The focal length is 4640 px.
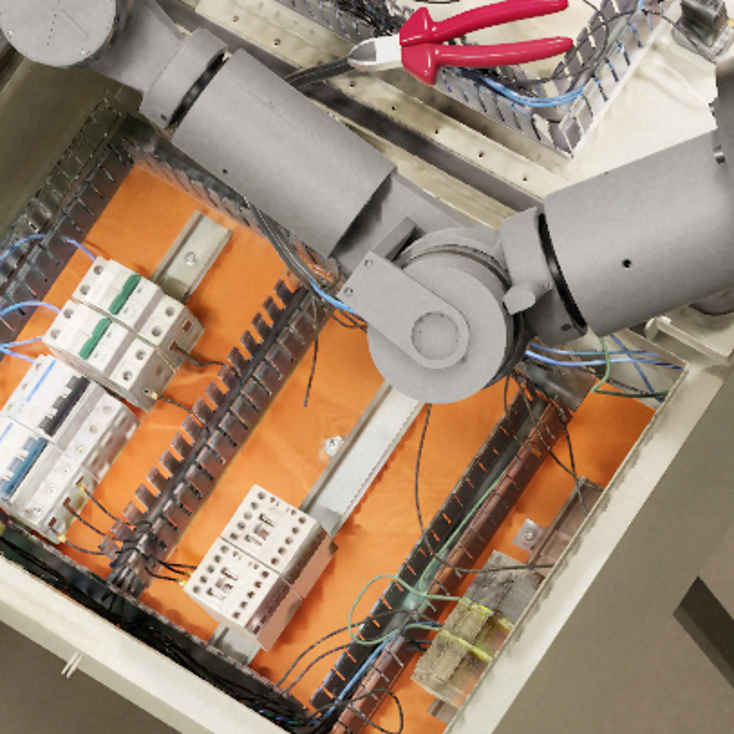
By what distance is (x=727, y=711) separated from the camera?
4.07 metres

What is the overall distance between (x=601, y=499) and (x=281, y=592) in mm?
272

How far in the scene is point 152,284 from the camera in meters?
3.33

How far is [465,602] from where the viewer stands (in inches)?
126.09

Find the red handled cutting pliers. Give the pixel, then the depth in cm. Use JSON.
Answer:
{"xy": [416, 51], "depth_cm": 316.4}

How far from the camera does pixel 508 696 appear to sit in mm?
3063

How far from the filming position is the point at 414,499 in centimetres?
329.7

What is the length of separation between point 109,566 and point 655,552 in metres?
0.43

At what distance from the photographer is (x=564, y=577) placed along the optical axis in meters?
3.08

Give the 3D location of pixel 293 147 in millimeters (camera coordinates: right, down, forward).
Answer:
(-45, -135, 2858)

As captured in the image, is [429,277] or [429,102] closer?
[429,277]

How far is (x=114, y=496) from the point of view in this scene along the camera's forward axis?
3358 millimetres

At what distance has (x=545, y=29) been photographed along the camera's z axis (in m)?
3.23

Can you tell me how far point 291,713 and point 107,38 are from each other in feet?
2.02

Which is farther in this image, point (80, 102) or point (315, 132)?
point (80, 102)

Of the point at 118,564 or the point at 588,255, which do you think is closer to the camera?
the point at 588,255

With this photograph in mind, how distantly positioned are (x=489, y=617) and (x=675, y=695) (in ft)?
3.10

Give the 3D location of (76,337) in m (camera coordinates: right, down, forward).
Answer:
(-0.208, -0.021, 3.332)
